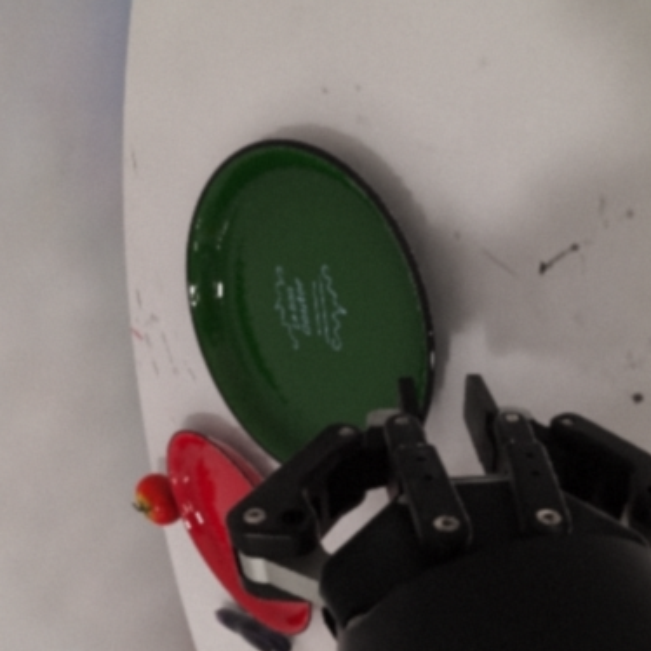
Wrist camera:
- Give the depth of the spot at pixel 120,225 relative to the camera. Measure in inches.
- 29.6 in.
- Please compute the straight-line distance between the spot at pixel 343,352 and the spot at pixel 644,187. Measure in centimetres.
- About 19.9 cm.
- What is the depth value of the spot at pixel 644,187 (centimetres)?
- Estimated at 16.2 cm.
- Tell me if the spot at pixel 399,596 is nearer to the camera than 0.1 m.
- Yes.
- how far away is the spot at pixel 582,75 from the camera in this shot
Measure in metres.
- Approximately 0.167 m.
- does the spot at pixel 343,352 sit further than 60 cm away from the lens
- No.
